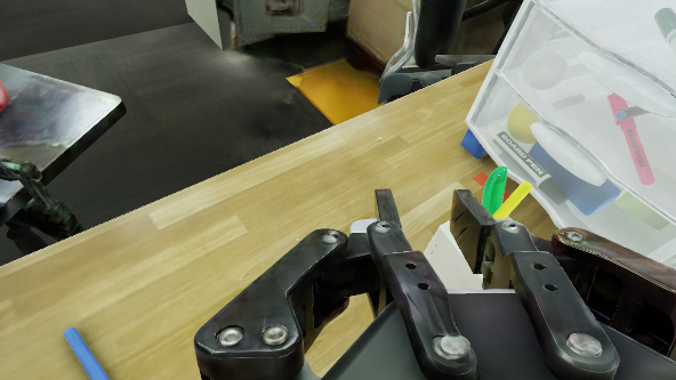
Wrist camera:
**Question:** Which one is farther, camera-wise: the blue pen at pixel (x=89, y=363) or the spot at (x=641, y=330)?
A. the blue pen at pixel (x=89, y=363)
B. the spot at (x=641, y=330)
**Answer:** A

**Question:** How far away does the yellow highlighter at pixel (x=500, y=211) sit from the point where this was shot?
A. 18.7 inches
B. 7.8 inches
C. 28.8 inches
D. 12.1 inches
**Answer:** D

**Question:** Depth to the spot at (x=248, y=334), please.
A. 1.9 inches
B. 3.1 inches
**Answer:** B

